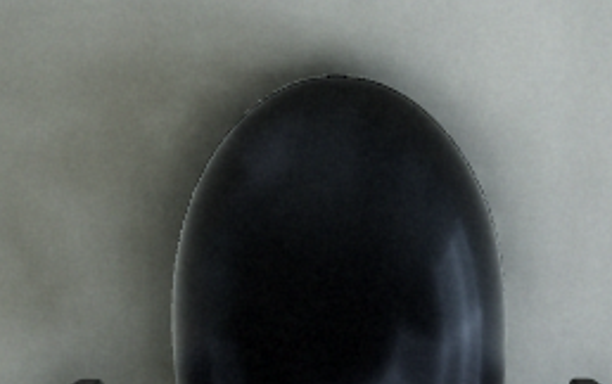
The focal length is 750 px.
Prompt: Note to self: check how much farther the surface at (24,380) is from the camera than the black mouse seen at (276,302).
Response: 5 centimeters

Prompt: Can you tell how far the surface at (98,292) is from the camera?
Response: 15 centimeters

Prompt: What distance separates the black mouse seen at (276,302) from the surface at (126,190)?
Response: 4 centimeters

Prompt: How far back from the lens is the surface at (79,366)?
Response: 16 centimeters

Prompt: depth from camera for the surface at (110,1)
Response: 12 centimeters

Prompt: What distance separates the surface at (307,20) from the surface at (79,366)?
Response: 9 centimeters

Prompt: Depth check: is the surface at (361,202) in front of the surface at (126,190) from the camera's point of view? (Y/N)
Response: Y

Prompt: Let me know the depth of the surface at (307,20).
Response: 12 centimeters

